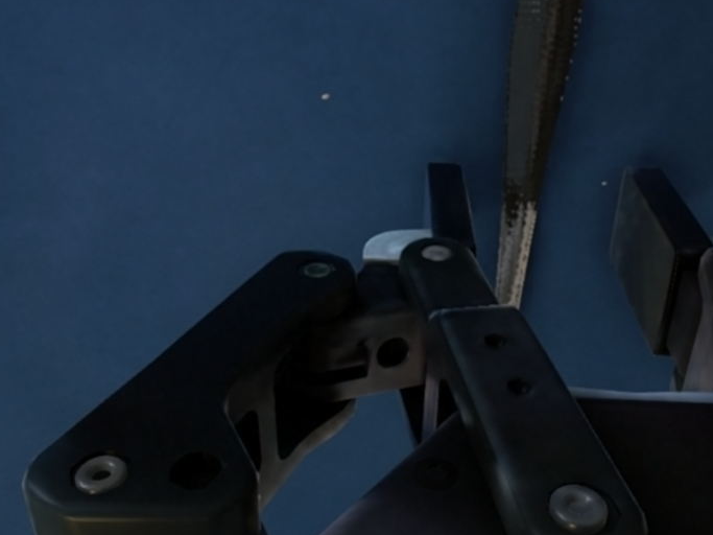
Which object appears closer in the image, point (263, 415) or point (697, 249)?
point (263, 415)

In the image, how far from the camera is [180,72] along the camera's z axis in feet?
0.554

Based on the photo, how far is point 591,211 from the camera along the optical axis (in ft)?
0.590

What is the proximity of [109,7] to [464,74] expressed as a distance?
0.073 metres

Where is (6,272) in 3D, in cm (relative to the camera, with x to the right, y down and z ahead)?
(-8.4, 0.1, 19.4)

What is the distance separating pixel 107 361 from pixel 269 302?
0.359 feet

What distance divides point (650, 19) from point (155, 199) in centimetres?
11.1

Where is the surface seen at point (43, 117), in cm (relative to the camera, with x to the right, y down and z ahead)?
(-6.7, -3.2, 17.5)

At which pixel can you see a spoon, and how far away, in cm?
(555,16), 15.7 cm

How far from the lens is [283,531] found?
0.233 m

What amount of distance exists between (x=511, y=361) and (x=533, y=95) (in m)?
0.087

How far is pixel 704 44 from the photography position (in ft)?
0.530

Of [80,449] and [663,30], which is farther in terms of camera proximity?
[663,30]

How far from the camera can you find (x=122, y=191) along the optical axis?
18.2 centimetres

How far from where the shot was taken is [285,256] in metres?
0.123

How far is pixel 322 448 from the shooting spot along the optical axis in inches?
8.53

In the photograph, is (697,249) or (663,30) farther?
(663,30)

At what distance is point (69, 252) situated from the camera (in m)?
0.191
